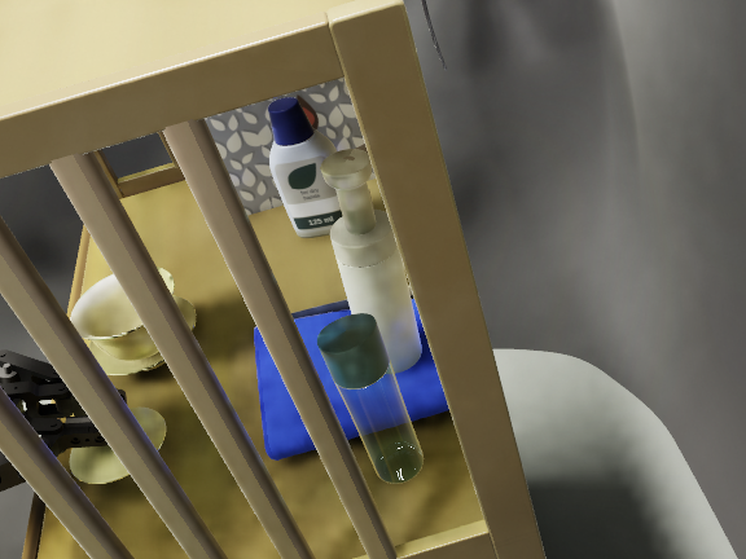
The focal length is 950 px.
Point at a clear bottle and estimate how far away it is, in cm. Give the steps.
Position in the image: (384, 417)
Endpoints: (361, 437), (409, 417)
Apparent size = sqrt((409 - 361)^2 + (437 - 417)^2) = 52 px
Physical size ≈ 3.5 cm
Distance = focal length * physical size / apparent size = 950 * 3.5 / 52 = 63.9 cm
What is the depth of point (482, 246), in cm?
176.4
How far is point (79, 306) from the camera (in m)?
0.80
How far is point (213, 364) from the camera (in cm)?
80.4
